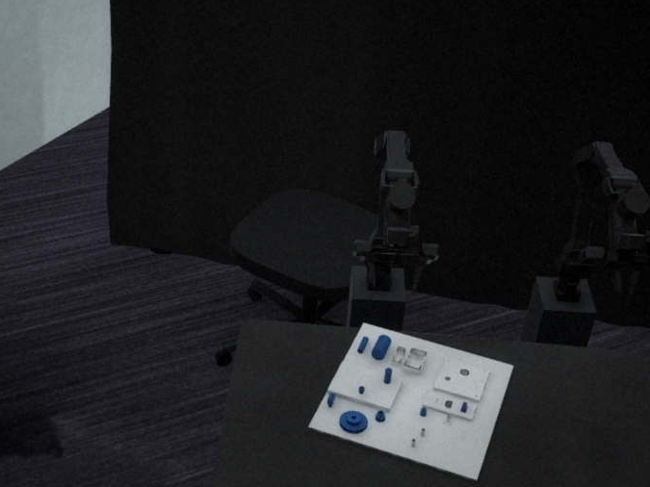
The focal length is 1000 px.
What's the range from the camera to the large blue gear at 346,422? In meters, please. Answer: 2.21
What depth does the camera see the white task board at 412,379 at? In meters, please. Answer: 2.34
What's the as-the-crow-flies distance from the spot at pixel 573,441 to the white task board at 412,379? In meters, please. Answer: 0.39
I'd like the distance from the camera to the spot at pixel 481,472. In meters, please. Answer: 2.14
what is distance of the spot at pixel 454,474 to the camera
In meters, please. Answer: 2.12
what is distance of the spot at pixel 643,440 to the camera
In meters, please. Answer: 2.24
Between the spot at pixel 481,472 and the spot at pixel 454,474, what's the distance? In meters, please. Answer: 0.06
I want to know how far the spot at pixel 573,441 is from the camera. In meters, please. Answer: 2.23
